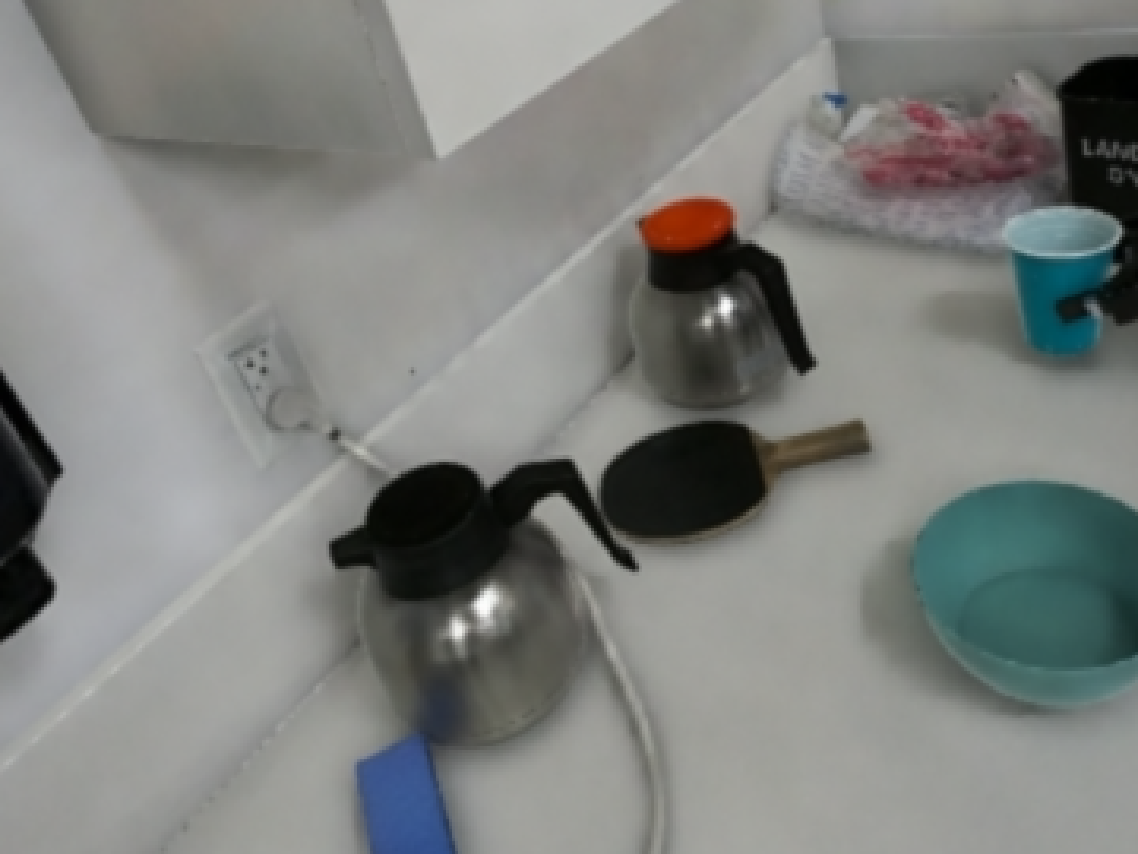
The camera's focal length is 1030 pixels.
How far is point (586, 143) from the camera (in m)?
1.060
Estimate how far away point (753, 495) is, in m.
0.896
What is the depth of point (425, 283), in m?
0.906
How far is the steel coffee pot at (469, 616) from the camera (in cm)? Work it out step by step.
Physical size ≈ 20.2 cm
Edges: (370, 662), (621, 547)
Apparent size = √((621 - 370)² + (662 - 547)²) = 276 px
Distance = focal length · physical size / apparent size = 1030 · 20.2 / 276 = 75.4 cm
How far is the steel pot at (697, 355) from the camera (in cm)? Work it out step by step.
Physical size ≈ 16.7 cm
Edges: (700, 246), (736, 406)
Apparent size = √((736 - 700)² + (406 - 246)²) = 164 px
Distance = focal length · physical size / apparent size = 1030 · 16.7 / 164 = 104.9 cm
